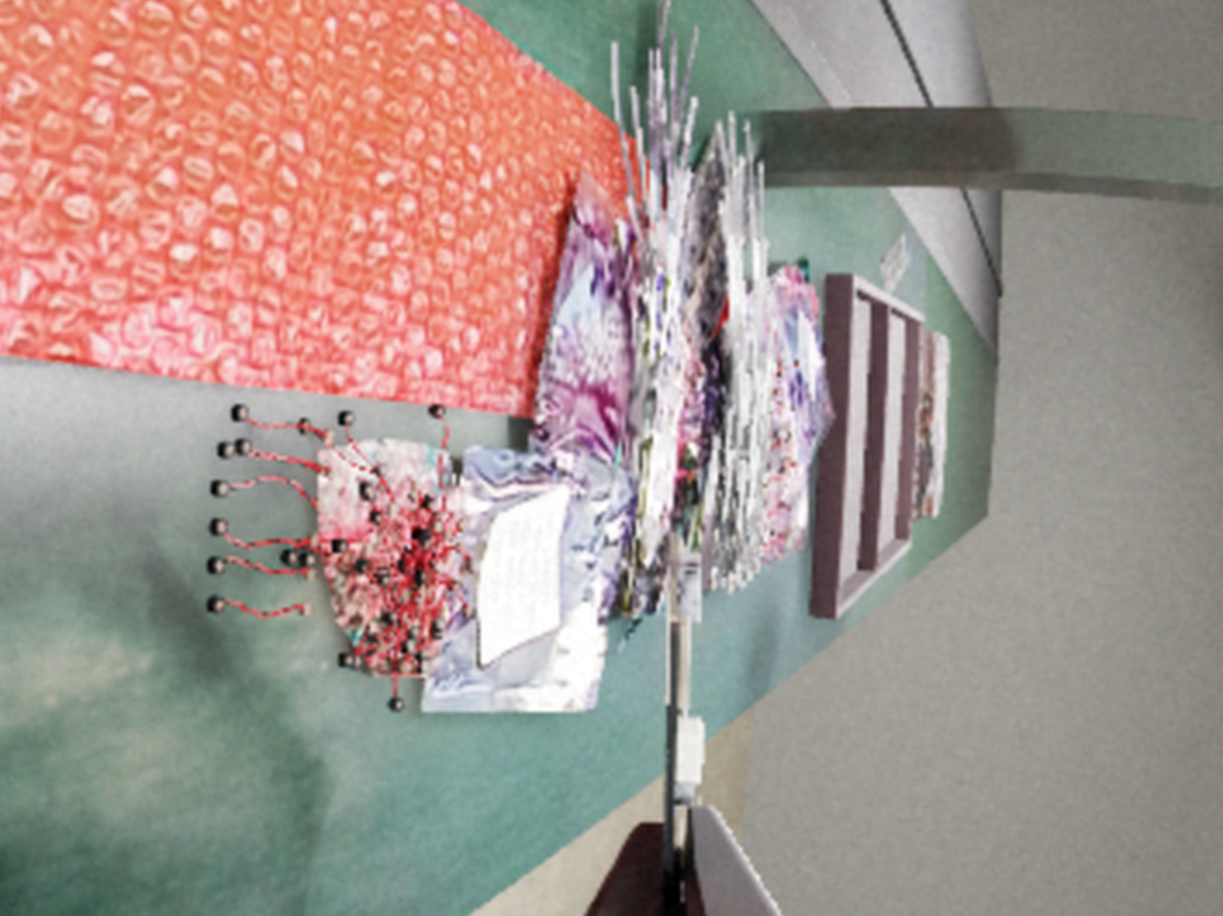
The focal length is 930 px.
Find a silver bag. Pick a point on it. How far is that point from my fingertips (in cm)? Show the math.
Where the fingertips would meet: at (673, 851), depth ~ 10.8 cm
Silver bag: at (537, 641), depth ~ 36.6 cm
Forward = object depth - fingertip depth = 36.6 - 10.8 = 25.8 cm
Right of the fingertips ~ -4.2 cm
Down from the fingertips ~ -1.1 cm
Total distance = sqrt(forward**2 + right**2 + down**2) = sqrt(25.8**2 + (-4.2)**2 + (-1.1)**2) = 26.2 cm
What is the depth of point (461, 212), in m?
0.290
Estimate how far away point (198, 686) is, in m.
0.226
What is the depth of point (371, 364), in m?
0.265
